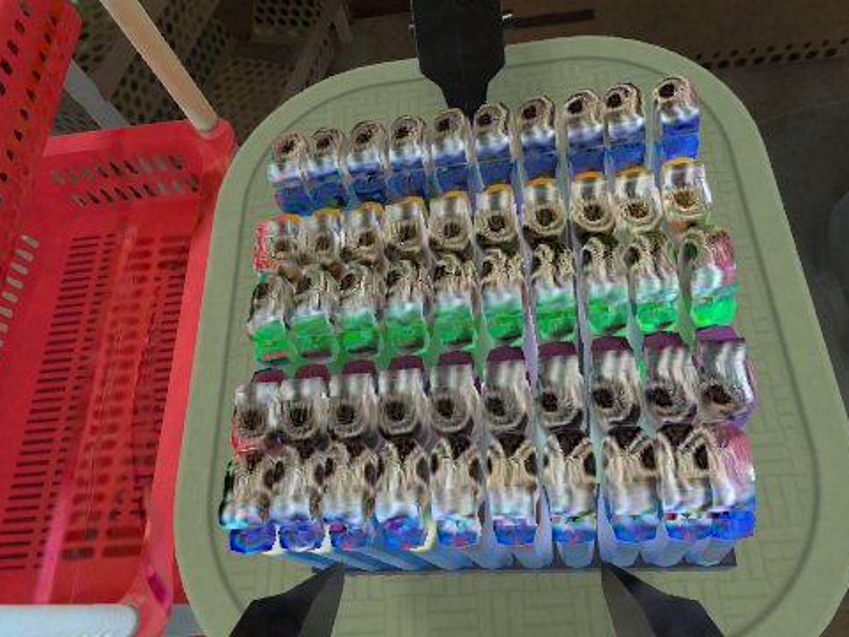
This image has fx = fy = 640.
- is the blue lighter at pixel (680, 92) on the gripper's right side
(yes/no)
= yes
- up or down in the cam view to aim at the blue lighter at pixel (680, 92)
= up
- What's the approach distance from the fingertips to the blue lighter at pixel (680, 92)? (Unit: m) Digits only.
= 0.017
